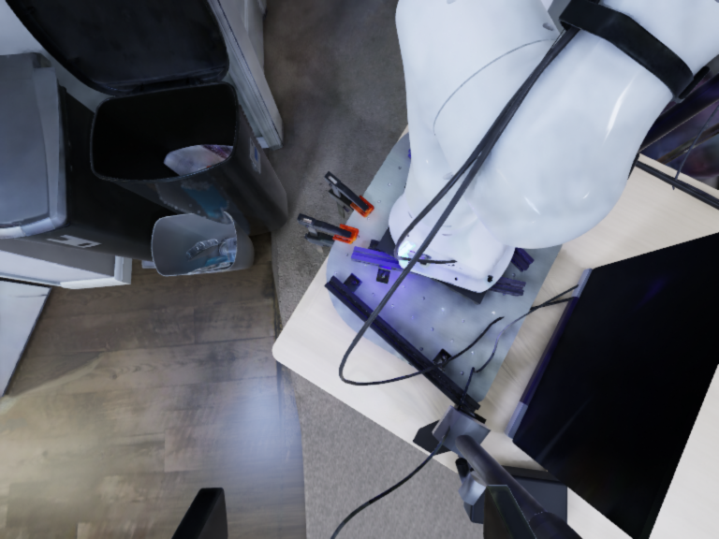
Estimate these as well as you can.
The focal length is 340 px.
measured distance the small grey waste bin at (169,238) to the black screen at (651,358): 1.298m
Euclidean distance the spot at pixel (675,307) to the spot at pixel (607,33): 0.349m
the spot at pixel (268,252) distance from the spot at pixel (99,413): 0.894m
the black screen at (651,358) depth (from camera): 0.381m
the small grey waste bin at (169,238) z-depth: 1.194m
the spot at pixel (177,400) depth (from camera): 1.325m
